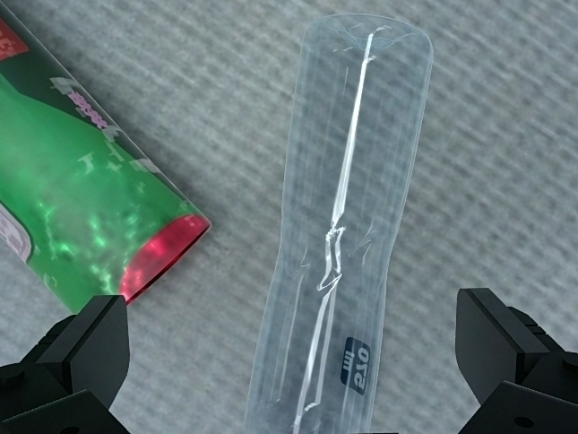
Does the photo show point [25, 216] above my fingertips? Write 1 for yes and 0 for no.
1.

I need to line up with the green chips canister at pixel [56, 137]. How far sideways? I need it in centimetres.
About 9.0 cm left, I think.

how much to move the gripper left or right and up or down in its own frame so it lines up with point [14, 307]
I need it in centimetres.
To center point [14, 307] on the tool axis, the gripper moves 13.6 cm left and 4.8 cm down.

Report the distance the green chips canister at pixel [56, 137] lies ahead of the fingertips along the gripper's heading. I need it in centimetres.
Still 7.3 cm.

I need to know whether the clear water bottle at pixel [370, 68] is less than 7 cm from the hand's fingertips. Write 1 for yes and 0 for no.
0

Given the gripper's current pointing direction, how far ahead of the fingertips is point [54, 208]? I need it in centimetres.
6.4 cm in the pointing direction.

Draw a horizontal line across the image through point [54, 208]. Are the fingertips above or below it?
In the image, the fingertips are below point [54, 208].

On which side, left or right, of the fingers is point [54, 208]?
Hmm, left.

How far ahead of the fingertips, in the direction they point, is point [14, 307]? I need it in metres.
Point [14, 307]: 0.120 m.

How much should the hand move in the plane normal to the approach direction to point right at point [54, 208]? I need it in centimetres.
Move the gripper 8.9 cm left and 1.5 cm up.

